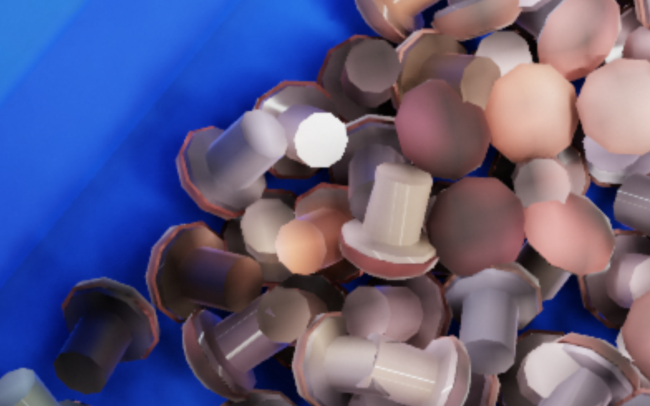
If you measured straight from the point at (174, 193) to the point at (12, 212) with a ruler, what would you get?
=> approx. 0.9 inches
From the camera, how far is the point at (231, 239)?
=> approx. 15.9 inches
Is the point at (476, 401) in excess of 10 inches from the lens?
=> yep
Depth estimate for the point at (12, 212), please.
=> approx. 15.6 inches
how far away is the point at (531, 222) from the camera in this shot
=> approx. 15.5 inches
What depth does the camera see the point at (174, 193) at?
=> approx. 16.1 inches
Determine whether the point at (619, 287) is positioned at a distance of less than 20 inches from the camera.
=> yep
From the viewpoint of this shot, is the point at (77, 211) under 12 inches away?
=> nope
